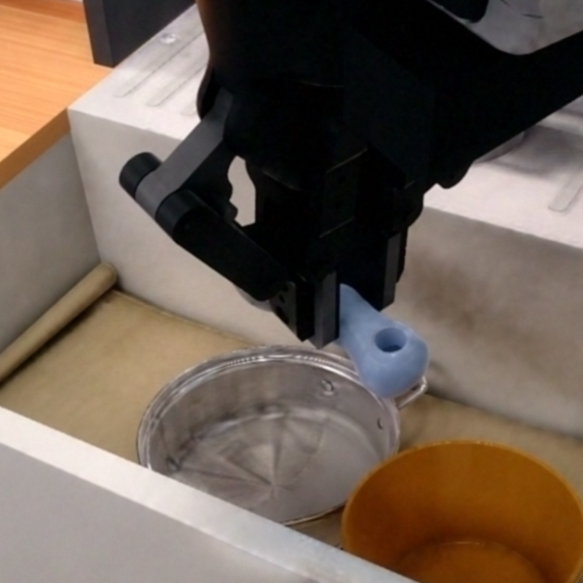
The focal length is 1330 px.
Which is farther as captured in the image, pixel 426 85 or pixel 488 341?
pixel 488 341

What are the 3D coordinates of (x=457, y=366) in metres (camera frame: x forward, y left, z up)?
(0.540, -0.067, -0.030)

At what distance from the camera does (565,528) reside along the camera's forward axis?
17.79 inches

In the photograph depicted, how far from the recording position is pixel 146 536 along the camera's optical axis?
422 mm

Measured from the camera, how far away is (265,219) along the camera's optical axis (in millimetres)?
384

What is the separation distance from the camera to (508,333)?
0.513 m

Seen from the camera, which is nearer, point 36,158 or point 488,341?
point 488,341

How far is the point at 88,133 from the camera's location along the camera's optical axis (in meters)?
0.575

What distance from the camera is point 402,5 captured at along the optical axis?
252 millimetres

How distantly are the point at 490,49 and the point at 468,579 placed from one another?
274 mm

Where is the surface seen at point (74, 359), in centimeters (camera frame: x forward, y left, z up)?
(59.3, 9.7, -3.0)

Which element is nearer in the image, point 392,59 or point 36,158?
point 392,59

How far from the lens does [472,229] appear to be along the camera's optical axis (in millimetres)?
491

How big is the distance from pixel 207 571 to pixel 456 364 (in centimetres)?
16.6

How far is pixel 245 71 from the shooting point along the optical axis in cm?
31.2

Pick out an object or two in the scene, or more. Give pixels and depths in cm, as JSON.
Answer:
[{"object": "utensil", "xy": [402, 360], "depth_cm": 40.3}]

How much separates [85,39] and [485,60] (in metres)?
0.404

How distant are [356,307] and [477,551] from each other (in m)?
0.120
